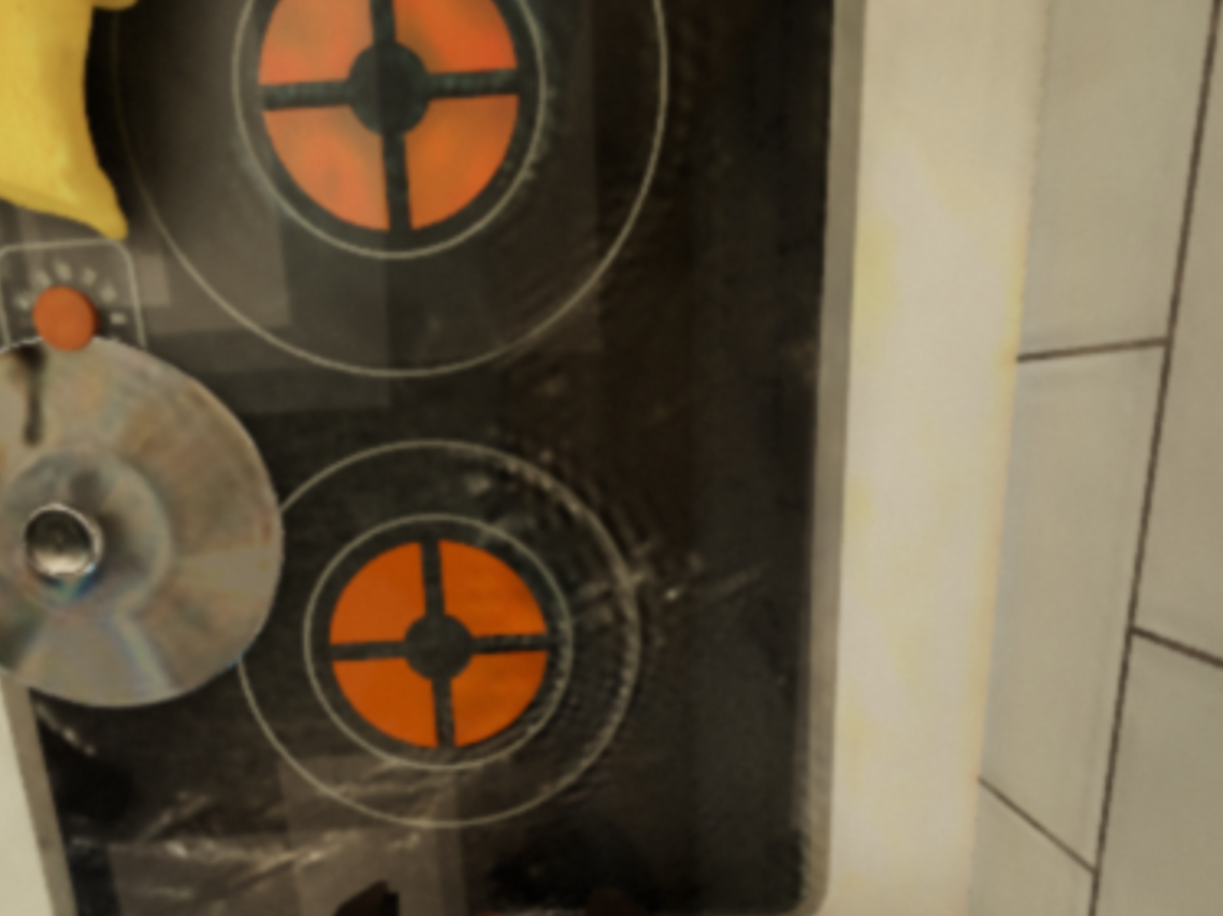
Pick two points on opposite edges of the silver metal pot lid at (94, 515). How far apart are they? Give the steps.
True span ≈ 8.2 cm
Endpoints: (94, 340), (94, 705)
Apparent span = 705 - 340 = 365 px
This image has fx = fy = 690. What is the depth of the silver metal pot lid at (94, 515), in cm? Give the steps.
Depth = focal length * true span / apparent span = 690 * 8.2 / 365 = 15.5 cm
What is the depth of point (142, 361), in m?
0.143
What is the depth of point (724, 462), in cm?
14.8
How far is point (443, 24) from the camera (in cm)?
13.1
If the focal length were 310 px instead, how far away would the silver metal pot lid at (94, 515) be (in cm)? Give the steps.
Depth = focal length * true span / apparent span = 310 * 8.2 / 365 = 7.0 cm
